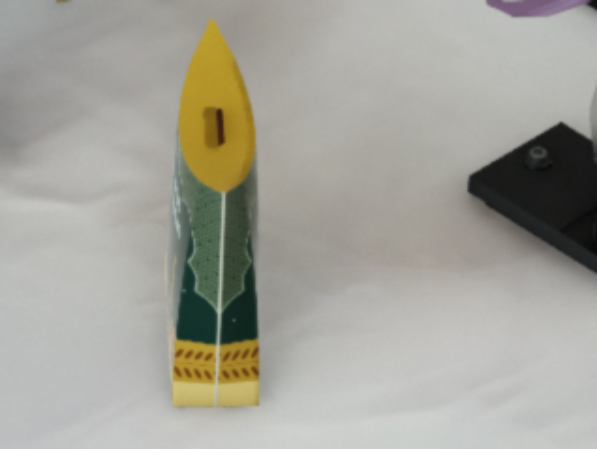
A ruler laid along the gift box at <203, 143> would read about 0.2 m.
